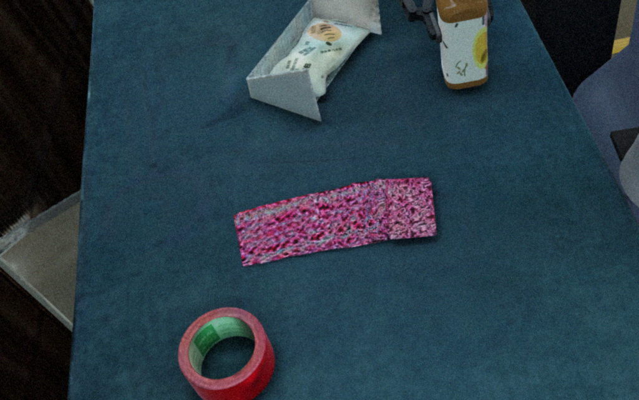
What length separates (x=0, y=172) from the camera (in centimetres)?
167.6

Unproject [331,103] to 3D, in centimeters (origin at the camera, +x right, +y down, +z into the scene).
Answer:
(1.8, -14.1, 109.5)

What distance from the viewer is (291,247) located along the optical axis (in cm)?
94.7

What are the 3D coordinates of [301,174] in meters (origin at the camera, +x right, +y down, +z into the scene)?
(-0.024, -0.034, 1.021)

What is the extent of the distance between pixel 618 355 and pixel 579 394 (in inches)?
2.44

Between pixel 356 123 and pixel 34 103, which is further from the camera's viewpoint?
pixel 34 103

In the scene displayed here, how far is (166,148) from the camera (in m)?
1.10

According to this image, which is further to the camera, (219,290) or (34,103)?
(34,103)

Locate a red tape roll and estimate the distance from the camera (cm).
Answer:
[208,325], 85.3 cm

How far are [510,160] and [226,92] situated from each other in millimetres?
443

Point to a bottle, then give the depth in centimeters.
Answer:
[453,25], 96.8 centimeters

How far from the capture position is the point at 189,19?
1.28 m

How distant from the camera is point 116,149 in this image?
3.658 ft

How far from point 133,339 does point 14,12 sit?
2.861 feet

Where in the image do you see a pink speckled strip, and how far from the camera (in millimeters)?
(308, 222), 967 millimeters

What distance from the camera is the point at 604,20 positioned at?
126.2 cm

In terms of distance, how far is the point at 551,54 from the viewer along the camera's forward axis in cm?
131.4

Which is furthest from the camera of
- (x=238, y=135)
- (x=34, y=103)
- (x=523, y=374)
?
(x=34, y=103)

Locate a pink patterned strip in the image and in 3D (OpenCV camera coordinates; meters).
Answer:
[342,220], at (0.030, 0.026, 0.959)

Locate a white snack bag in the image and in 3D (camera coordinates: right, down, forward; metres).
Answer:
(324, 58), at (0.008, -0.210, 1.110)

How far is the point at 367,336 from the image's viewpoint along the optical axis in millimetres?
856

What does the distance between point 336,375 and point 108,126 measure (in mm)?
556
